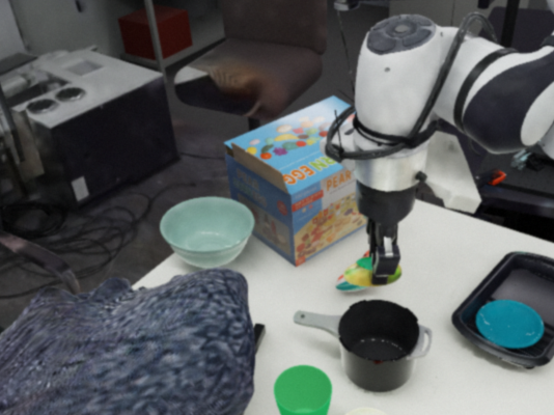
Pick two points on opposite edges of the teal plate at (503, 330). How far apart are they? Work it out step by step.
Physical size ~ 10.0 cm
Opposite edges: (476, 324), (543, 324)
Size in the image = 543 - 476 = 67 px
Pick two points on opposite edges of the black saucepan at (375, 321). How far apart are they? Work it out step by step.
Physical size ~ 11.4 cm
Opposite edges: (341, 357), (395, 302)
Size in the image = sqrt((395 - 341)**2 + (357 - 302)**2) = 77 px
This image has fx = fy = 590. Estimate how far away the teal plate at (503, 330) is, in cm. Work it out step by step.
Distance from the camera = focal length * physical size / size in the image = 590 * 10.0 / 67 = 88.1 cm
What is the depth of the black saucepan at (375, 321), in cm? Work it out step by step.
Distance from the camera = focal length * physical size / size in the image = 590 * 11.4 / 77 = 87.4 cm
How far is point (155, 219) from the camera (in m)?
2.54
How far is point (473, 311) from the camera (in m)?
0.95
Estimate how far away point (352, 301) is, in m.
1.00
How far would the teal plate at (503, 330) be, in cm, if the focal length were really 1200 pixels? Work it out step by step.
Distance from the camera = focal length * physical size / size in the image = 1200 * 10.0 / 67 = 179.1 cm
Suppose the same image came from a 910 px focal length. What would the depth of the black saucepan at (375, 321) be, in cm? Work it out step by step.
Distance from the camera = focal length * physical size / size in the image = 910 * 11.4 / 77 = 134.7 cm
